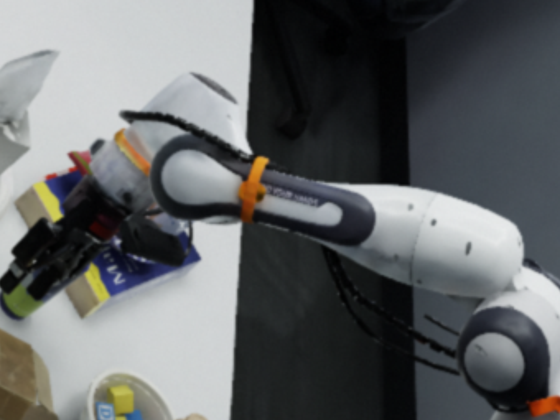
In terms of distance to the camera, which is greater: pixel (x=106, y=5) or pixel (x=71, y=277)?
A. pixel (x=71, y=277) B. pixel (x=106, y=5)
B
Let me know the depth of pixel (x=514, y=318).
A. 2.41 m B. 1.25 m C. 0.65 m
A
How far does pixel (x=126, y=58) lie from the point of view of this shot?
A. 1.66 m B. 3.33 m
B
